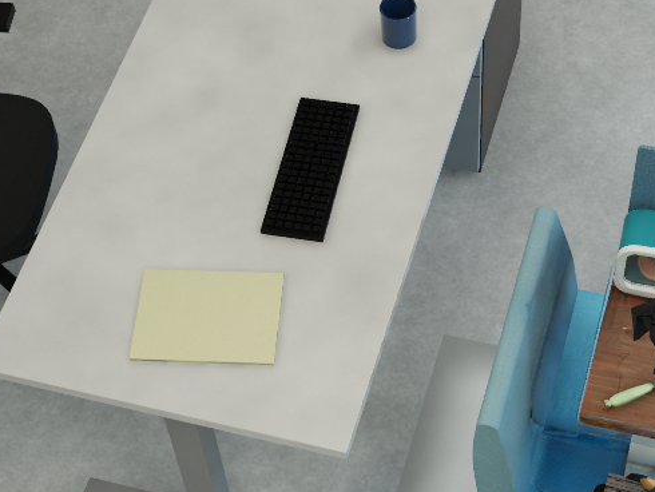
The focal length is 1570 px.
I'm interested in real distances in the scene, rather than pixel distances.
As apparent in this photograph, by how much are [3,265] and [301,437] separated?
1.445 metres

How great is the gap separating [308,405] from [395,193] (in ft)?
1.719

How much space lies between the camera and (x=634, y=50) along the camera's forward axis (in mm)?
4370

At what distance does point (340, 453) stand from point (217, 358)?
311mm

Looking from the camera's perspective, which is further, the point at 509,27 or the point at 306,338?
the point at 509,27

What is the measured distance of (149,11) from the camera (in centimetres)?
356.7

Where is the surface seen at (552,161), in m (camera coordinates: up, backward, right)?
(0.224, -4.160, 0.595)

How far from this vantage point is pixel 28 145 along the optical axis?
3675 mm

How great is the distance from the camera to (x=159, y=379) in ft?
9.829

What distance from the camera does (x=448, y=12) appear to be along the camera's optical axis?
3507mm

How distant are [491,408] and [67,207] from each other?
99.8cm

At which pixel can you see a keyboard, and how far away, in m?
(306, 197), 3.204 m

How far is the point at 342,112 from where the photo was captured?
333.2cm

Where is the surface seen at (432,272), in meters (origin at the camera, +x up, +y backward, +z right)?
(-0.066, -3.976, 0.265)

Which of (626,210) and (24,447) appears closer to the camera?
(24,447)

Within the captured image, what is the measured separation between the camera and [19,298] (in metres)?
3.126

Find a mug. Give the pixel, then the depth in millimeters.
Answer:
[397, 27], 3390 millimeters

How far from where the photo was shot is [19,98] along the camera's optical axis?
12.342 feet
